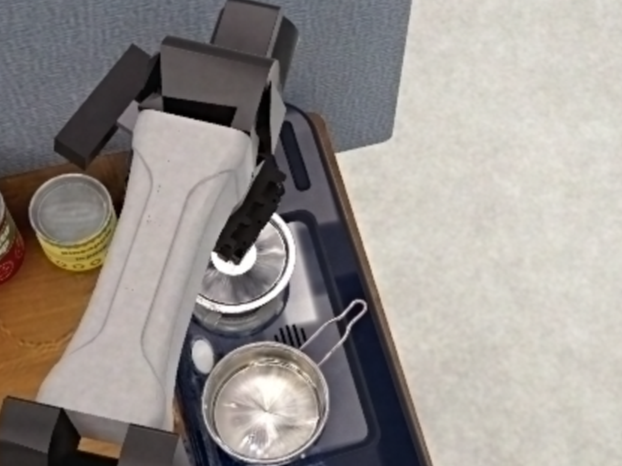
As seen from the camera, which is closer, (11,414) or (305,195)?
(11,414)

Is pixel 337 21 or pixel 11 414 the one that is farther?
pixel 337 21

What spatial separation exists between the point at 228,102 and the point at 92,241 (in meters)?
0.36

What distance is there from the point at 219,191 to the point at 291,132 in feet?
1.34

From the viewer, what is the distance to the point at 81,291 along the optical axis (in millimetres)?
1053

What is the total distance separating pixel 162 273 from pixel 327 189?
419 mm

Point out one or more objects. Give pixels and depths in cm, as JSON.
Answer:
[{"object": "silver metal pan", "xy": [267, 421], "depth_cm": 94.9}, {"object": "pineapple can", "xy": [93, 253], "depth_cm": 103.8}]

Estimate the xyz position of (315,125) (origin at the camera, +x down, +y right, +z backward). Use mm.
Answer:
(-99, 5, -1086)

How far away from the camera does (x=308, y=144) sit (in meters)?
1.07

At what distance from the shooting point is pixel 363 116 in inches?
47.06

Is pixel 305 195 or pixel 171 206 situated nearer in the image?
pixel 171 206

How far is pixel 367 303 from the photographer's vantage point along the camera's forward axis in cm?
100.4

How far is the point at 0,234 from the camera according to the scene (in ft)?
3.27

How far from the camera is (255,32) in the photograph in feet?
2.55

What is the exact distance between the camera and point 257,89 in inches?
27.55

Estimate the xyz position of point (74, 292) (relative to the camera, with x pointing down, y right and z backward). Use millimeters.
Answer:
(52, -203, -1052)

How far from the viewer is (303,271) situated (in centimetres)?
101.9

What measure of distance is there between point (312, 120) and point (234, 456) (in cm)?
33.2
